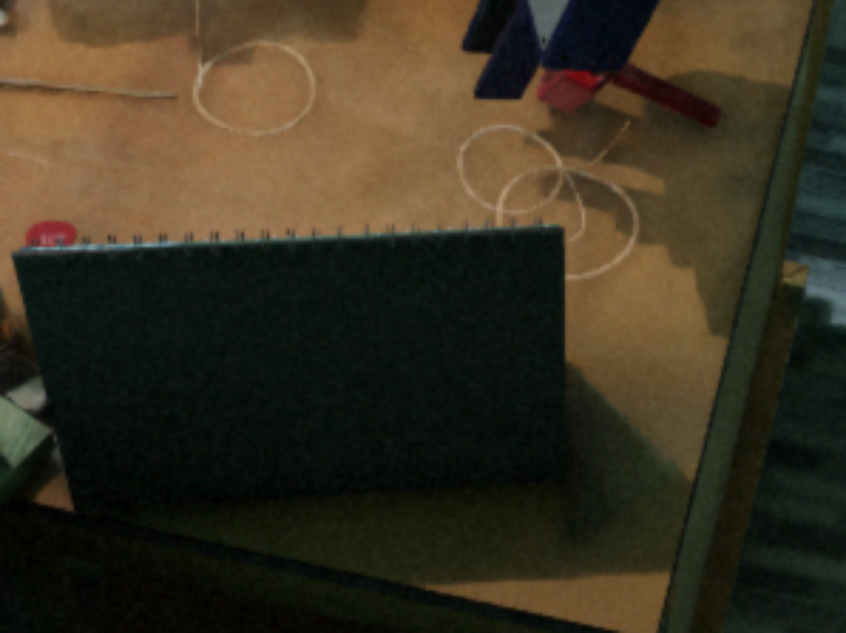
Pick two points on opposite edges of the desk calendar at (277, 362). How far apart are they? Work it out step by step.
Actual size ≈ 25.5 cm
Endpoints: (39, 376), (564, 347)
Size in pixels = √((564 - 39)² + (376 - 347)²) = 526 px
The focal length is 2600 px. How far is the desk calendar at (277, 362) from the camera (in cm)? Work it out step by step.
Depth = focal length · actual size / size in pixels = 2600 · 25.5 / 526 = 126.0 cm
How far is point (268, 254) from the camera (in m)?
1.215
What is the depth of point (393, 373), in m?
1.291
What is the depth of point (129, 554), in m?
1.433
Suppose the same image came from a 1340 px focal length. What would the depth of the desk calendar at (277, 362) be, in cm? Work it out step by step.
Depth = focal length · actual size / size in pixels = 1340 · 25.5 / 526 = 65.0 cm
